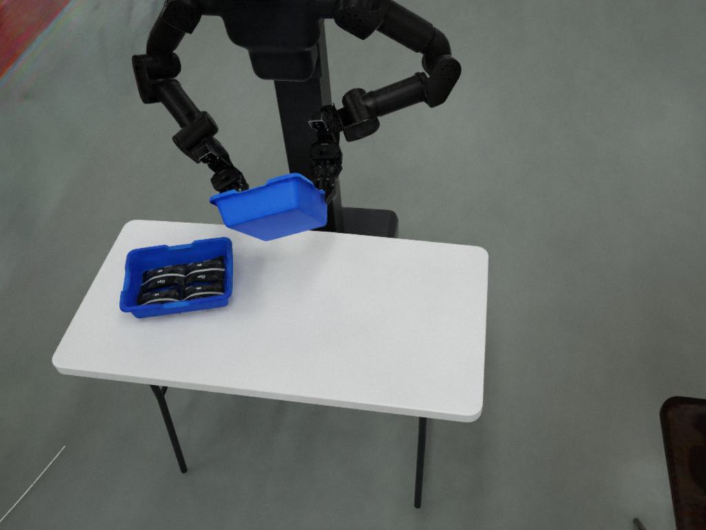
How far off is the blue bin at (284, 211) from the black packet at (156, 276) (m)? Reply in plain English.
Close to 0.62 meters.
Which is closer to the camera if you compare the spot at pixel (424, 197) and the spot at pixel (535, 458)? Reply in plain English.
The spot at pixel (535, 458) is nearer.
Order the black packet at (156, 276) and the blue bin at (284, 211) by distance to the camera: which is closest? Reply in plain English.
Pretty sure it's the blue bin.
